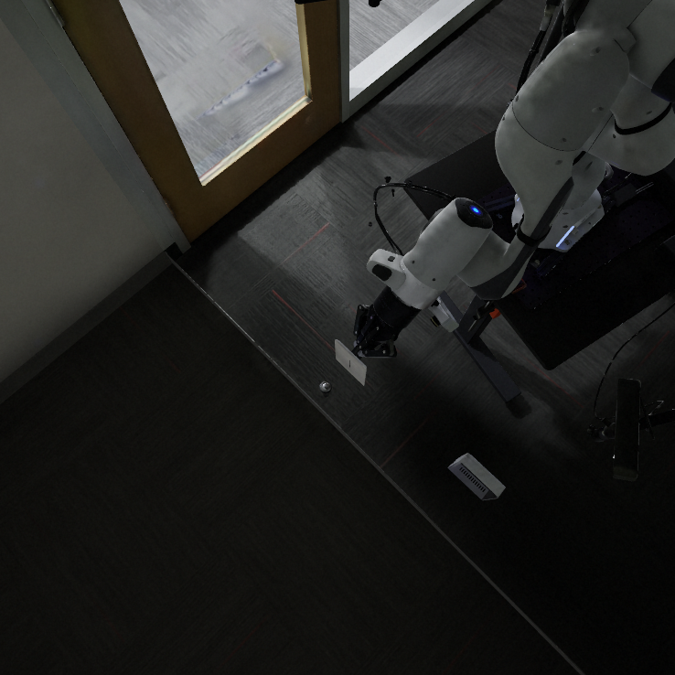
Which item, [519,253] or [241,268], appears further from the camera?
[241,268]

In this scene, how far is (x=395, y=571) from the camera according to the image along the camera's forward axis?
1.815m

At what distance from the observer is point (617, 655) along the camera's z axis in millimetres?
1714

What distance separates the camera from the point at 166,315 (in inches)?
84.97

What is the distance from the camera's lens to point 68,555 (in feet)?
6.097

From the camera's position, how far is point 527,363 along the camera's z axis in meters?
2.052

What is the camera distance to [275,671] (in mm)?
1723

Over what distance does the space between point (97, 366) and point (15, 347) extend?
29.8 centimetres

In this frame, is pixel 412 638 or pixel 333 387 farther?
pixel 333 387

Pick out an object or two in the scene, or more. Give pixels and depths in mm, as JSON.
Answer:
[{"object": "white square plate", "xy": [349, 358], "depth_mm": 924}, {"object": "thermostat", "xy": [492, 487], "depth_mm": 833}]

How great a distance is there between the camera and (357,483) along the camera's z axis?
1916 millimetres

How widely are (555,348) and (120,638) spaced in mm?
1705

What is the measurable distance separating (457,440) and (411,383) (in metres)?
0.278

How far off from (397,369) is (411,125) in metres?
1.202

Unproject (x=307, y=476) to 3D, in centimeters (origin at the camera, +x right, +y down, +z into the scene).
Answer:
(-11.1, 52.2, 192.8)

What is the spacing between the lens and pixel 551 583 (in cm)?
178.9

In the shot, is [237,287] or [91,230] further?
[237,287]

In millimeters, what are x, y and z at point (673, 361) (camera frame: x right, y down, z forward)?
(1334, 96, 2040)
